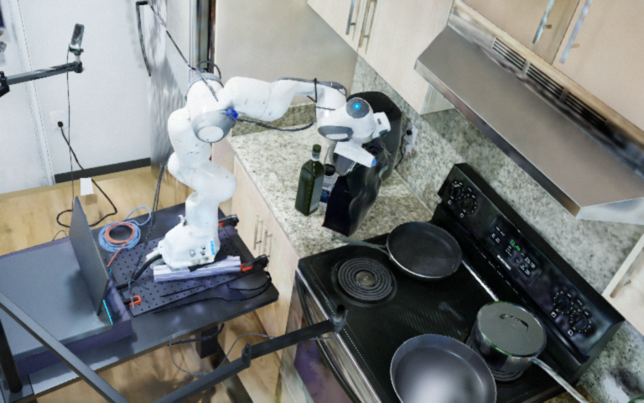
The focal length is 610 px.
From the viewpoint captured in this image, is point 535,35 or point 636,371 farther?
point 636,371

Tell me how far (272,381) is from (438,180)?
1.199 meters

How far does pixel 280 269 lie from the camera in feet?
8.422

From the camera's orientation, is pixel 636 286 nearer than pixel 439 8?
Yes

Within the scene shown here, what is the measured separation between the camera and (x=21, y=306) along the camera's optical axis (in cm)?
188.4

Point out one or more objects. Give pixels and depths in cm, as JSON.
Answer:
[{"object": "metal pot", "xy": [487, 350], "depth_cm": 186.0}, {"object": "dark green glass bottle", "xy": [312, 196], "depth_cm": 230.7}, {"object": "black frying pan", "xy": [436, 259], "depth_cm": 220.4}]

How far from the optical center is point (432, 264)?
7.159 feet

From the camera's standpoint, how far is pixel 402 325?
1.977 metres

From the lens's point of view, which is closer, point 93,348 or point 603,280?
point 603,280

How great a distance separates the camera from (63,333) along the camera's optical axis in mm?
1834

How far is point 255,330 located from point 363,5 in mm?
1651

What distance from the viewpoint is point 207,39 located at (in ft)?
7.774

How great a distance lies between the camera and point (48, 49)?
3.031 m

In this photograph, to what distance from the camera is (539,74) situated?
1.463 meters

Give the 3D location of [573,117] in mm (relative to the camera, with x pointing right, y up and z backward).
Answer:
(580, 194, -1400)

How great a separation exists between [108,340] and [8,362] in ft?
1.040

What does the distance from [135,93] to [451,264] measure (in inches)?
83.36

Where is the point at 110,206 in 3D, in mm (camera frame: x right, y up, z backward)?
(-1208, -31, -3473)
